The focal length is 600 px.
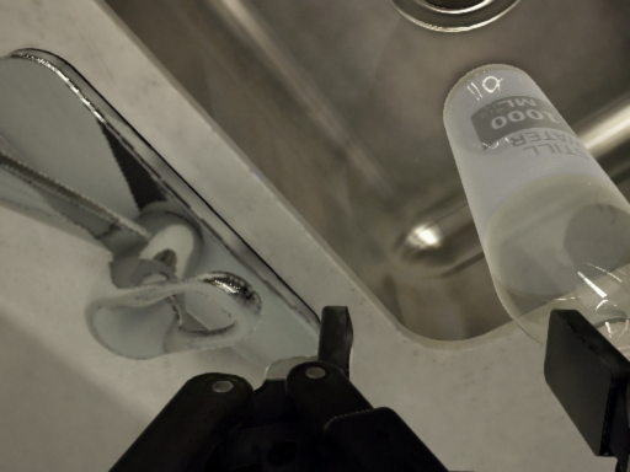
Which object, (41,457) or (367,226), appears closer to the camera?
(41,457)

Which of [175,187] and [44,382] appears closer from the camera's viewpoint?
[175,187]

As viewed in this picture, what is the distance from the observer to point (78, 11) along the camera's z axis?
11.64 inches

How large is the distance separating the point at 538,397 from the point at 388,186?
20.2 centimetres

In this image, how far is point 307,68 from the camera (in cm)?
45.6

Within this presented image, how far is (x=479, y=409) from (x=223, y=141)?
0.27 metres

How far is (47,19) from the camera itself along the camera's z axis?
11.75 inches

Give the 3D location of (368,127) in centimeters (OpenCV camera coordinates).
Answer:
(4.3, -8.7, 47.9)

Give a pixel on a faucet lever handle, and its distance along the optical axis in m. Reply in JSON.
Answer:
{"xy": [127, 301], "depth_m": 0.239}

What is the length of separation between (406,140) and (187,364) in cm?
24.3

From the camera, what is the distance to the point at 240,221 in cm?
35.7

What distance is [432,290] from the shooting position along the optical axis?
47.9cm

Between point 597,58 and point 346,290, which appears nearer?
point 346,290

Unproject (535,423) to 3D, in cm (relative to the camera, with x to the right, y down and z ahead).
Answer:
(16.2, 13.8, 43.8)

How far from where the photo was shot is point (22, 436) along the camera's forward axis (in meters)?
0.37

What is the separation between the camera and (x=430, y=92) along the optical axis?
0.46 metres

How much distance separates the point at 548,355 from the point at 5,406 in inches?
13.24

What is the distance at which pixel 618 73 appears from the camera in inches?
17.48
